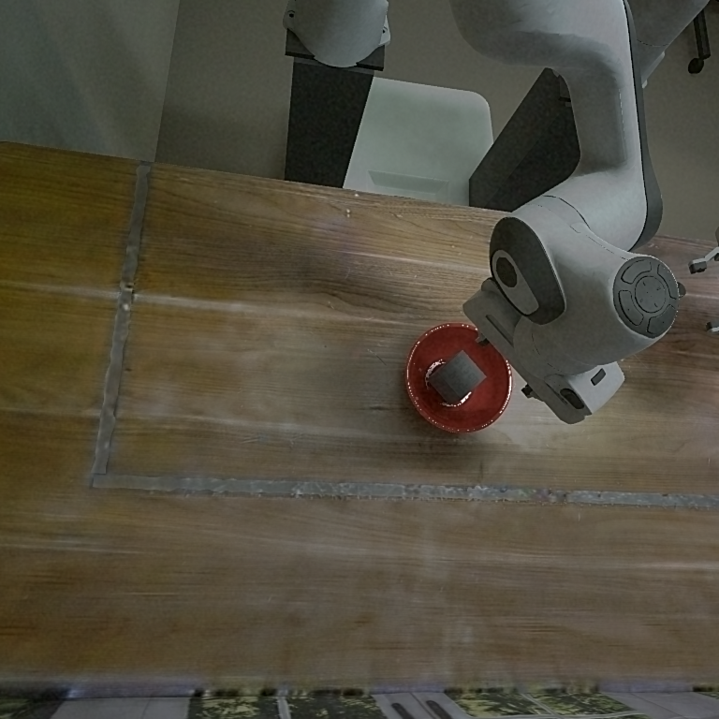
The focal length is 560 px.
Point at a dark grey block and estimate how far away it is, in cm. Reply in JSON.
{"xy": [460, 381], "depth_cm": 80.6}
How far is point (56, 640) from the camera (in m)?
0.699
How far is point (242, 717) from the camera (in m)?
0.660
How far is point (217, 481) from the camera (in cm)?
77.4
